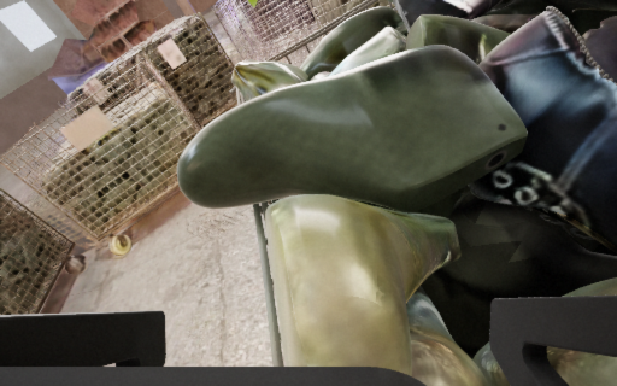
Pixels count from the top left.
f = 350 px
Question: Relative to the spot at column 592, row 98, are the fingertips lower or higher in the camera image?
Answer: lower

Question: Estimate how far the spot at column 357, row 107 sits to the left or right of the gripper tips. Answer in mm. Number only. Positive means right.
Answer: 32

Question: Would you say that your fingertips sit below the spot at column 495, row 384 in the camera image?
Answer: no

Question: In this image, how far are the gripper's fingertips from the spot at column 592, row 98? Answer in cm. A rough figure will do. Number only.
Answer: 25

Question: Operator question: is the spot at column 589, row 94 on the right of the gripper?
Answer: yes

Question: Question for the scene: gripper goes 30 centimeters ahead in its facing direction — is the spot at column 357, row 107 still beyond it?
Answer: no

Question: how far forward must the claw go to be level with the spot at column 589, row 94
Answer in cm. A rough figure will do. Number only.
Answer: 15

